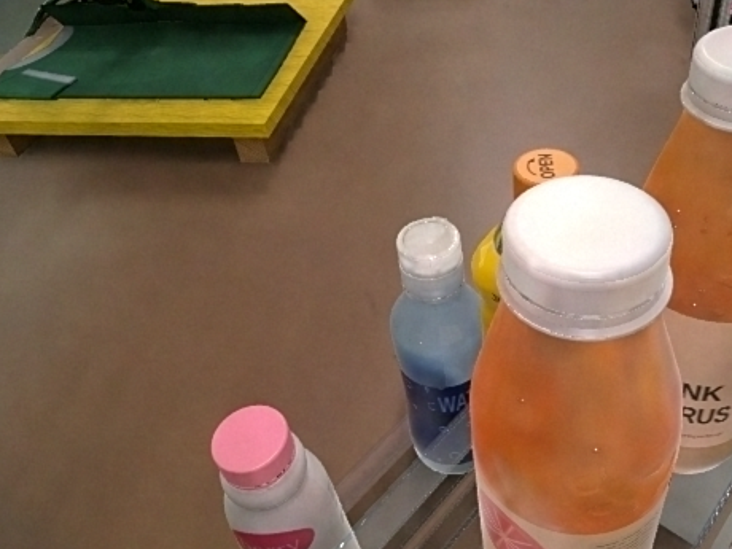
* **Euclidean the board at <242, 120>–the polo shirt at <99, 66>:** 303 mm
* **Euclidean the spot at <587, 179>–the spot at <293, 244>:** 617 mm
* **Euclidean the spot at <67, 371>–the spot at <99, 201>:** 281 mm
